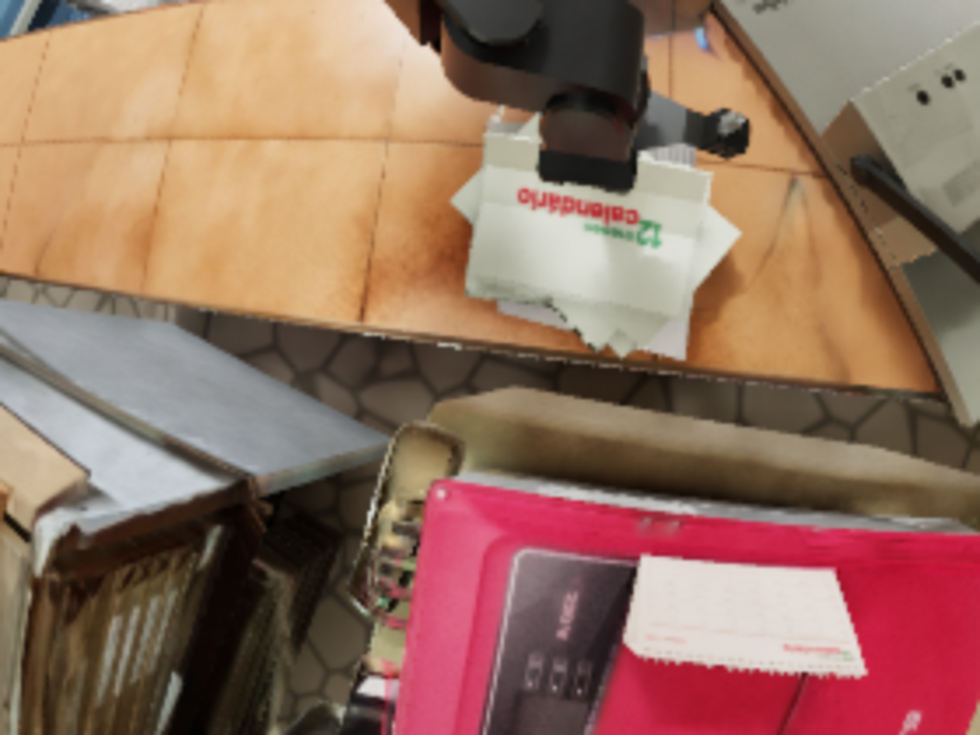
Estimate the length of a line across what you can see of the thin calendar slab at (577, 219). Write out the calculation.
Actual size ≈ 19.5 cm
Endpoints: (483, 200), (692, 244)
Size in the image = √((692 − 483)² + (244 − 200)²) = 214 px
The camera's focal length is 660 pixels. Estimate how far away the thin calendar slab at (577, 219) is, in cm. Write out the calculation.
Distance = focal length × actual size / size in the image = 660 × 19.5 / 214 = 60.1 cm
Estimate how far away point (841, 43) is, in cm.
52.5
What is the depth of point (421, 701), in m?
0.60
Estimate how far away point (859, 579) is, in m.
0.49
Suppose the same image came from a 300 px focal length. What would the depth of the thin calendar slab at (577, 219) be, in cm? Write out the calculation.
Distance = focal length × actual size / size in the image = 300 × 19.5 / 214 = 27.3 cm
